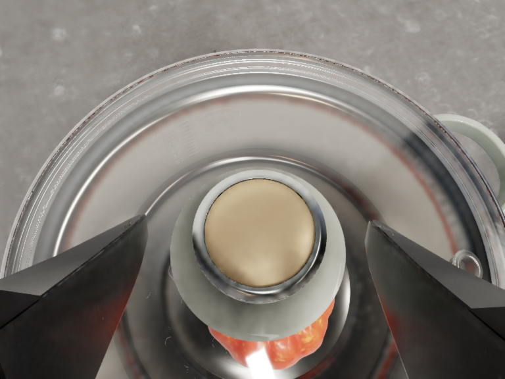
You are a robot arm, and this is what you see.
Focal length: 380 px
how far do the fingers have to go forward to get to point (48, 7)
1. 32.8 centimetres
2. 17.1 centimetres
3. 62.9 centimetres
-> 1
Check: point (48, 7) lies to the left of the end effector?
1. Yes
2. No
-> 1
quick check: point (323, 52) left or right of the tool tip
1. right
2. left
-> 1
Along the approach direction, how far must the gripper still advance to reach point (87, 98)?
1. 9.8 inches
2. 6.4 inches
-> 1
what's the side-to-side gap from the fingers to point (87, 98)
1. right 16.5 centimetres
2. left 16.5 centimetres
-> 2
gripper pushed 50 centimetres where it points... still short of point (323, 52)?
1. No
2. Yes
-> 1
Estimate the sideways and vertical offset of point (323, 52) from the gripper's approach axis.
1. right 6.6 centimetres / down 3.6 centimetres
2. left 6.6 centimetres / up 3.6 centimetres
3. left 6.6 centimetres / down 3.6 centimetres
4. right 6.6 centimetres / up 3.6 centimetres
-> 4
